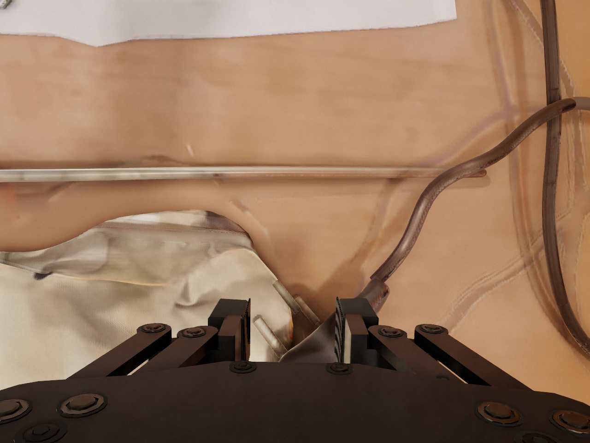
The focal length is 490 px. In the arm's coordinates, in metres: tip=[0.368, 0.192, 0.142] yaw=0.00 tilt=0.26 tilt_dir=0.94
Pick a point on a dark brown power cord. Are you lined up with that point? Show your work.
Dark brown power cord: pixel (553, 113)
Where the gripper would land: (262, 295)
Error right in the image ≈ 0.125 m
Error up in the image ≈ 0.082 m
Image right, in the arm's axes = (cos(yaw), sin(yaw)) = (cos(0.00), sin(0.00)) = (1.000, 0.000)
Image up, in the arm's axes = (-sin(yaw), cos(yaw)) = (0.000, 1.000)
Move = error right · image right + error up · image up = 0.125 · (1.000, 0.000) + 0.082 · (0.000, 1.000) = (0.125, 0.082) m
New position = tip + move = (0.368, 0.192) + (0.125, 0.082) = (0.493, 0.274) m
Length of the move = √(0.125² + 0.082²) = 0.149 m
Lined up (within 0.02 m)? 0.149 ≥ 0.02, so no
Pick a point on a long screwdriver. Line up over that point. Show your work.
Long screwdriver: pixel (20, 176)
Where the gripper would land: (262, 295)
Error right in the image ≈ -0.106 m
Error up in the image ≈ 0.053 m
Image right, in the arm's axes = (cos(yaw), sin(yaw)) = (cos(0.00), sin(0.00)) = (1.000, 0.000)
Image up, in the arm's axes = (-sin(yaw), cos(yaw)) = (0.000, 1.000)
Move = error right · image right + error up · image up = -0.106 · (1.000, 0.000) + 0.053 · (0.000, 1.000) = (-0.106, 0.053) m
New position = tip + move = (0.368, 0.192) + (-0.106, 0.053) = (0.262, 0.245) m
Length of the move = √((-0.106)² + 0.053²) = 0.119 m
Lined up before moving (within 0.02 m)? 0.119 ≥ 0.02, so no
